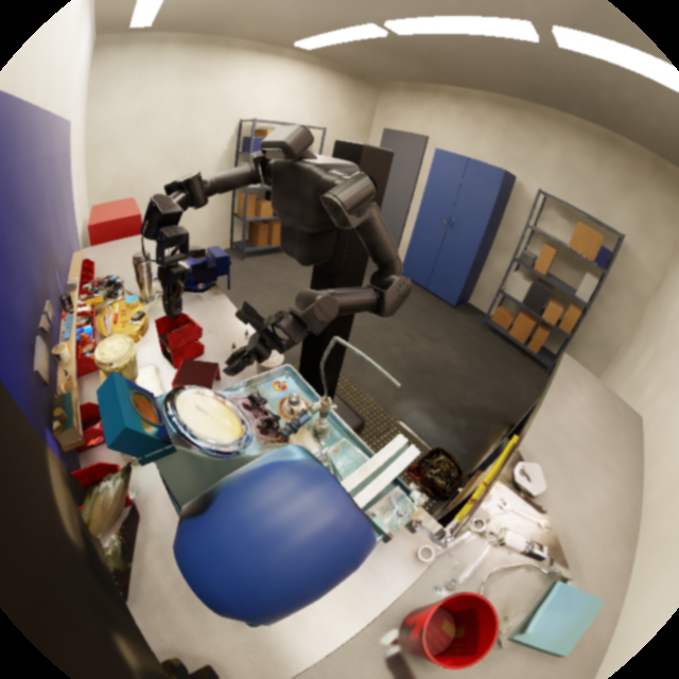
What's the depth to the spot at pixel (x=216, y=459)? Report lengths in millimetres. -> Maybe 465 millimetres.
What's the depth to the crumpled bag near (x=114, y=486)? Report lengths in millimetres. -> Maybe 462 millimetres.
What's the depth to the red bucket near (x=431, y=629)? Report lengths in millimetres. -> Maybe 398 millimetres.
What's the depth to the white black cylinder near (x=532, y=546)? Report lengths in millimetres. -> Maybe 553 millimetres.
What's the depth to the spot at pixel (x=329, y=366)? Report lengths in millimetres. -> Maybe 1470 millimetres.
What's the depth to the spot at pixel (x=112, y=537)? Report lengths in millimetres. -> Maybe 433 millimetres.
